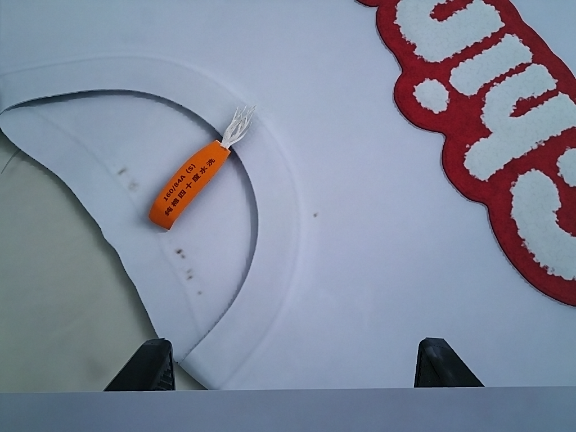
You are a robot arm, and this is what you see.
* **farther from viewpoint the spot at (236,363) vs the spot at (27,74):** the spot at (27,74)
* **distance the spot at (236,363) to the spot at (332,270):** 61 mm
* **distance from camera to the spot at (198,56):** 326 mm
